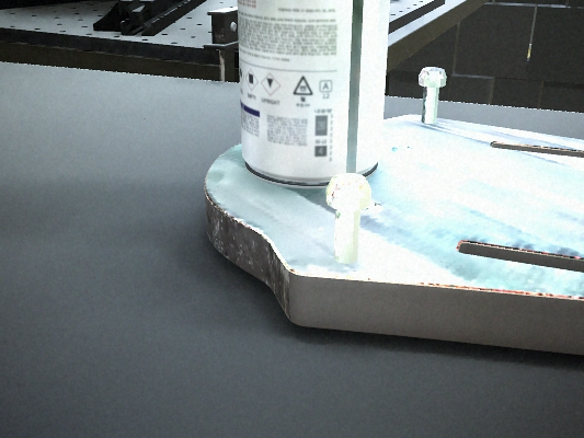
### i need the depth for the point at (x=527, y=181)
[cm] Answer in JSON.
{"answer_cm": 28.0}

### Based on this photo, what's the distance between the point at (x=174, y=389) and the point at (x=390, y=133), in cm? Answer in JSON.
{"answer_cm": 19.2}

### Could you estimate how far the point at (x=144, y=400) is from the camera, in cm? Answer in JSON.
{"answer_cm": 18.7}

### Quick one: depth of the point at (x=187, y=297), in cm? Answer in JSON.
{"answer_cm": 23.6}

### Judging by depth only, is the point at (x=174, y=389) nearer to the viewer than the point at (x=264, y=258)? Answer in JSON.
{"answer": true}

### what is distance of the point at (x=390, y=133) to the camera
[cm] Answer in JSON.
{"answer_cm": 33.8}

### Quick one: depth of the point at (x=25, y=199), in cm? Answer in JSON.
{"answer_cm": 31.2}

